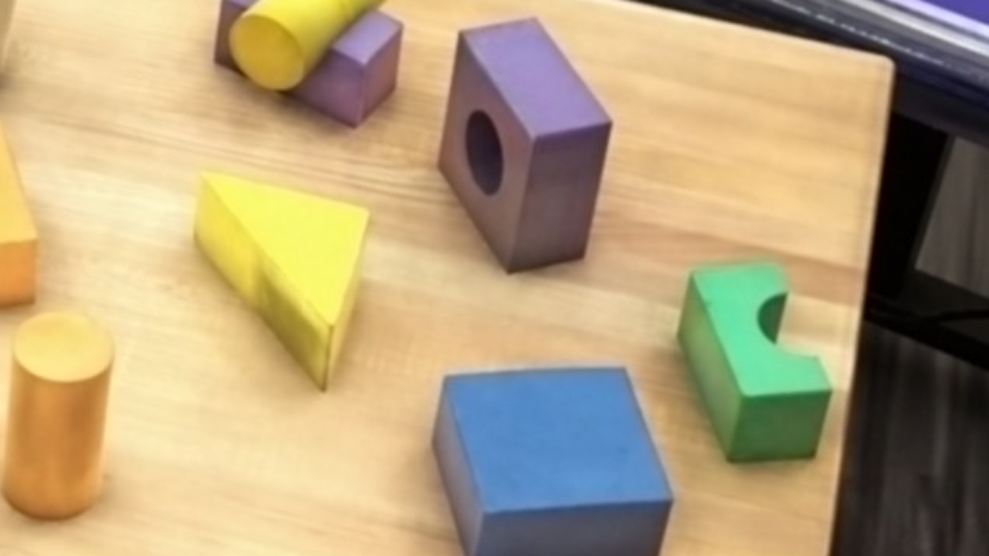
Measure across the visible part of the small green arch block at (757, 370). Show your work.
True size ≈ 8.6 cm
Edge pixels: (714, 268), (794, 459)
Size in pixels = √((794 - 714)² + (459 - 268)²) = 207 px
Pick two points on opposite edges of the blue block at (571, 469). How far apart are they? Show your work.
True size ≈ 8.7 cm
Edge pixels: (440, 478), (661, 463)
Size in pixels = √((661 - 440)² + (478 - 463)²) = 222 px
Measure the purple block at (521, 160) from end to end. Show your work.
True size ≈ 10.6 cm
Edge pixels: (504, 270), (543, 26)
Size in pixels = √((543 - 504)² + (270 - 26)²) = 247 px
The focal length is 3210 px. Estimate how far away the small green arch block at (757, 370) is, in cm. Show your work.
Depth = focal length · true size / size in pixels = 3210 · 8.6 / 207 = 133.4 cm
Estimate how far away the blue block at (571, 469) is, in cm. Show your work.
Depth = focal length · true size / size in pixels = 3210 · 8.7 / 222 = 125.8 cm
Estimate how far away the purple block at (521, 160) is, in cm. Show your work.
Depth = focal length · true size / size in pixels = 3210 · 10.6 / 247 = 137.8 cm
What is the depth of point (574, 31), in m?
1.50
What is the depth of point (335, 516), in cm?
124.7
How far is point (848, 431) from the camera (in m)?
2.72
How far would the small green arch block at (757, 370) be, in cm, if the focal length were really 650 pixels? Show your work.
Depth = focal length · true size / size in pixels = 650 · 8.6 / 207 = 27.0 cm
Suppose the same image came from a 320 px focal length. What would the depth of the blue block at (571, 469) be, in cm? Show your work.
Depth = focal length · true size / size in pixels = 320 · 8.7 / 222 = 12.5 cm
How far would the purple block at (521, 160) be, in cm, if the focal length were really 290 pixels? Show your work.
Depth = focal length · true size / size in pixels = 290 · 10.6 / 247 = 12.4 cm
